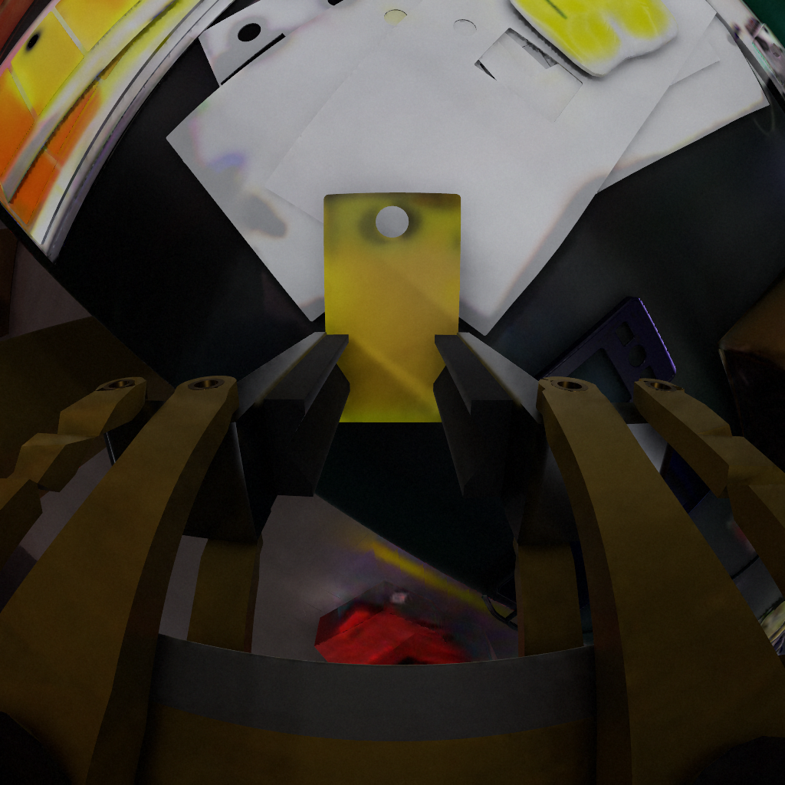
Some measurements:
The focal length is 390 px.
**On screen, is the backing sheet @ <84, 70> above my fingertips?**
Yes.

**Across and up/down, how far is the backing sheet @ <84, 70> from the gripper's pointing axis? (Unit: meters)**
In the gripper's own frame, pointing the fingers straight at the backing sheet @ <84, 70> calls for a shift of 0.167m left and 0.163m up.

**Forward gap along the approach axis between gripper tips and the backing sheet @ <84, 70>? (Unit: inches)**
About 1.2in along the axis.

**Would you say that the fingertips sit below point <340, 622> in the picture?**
No.

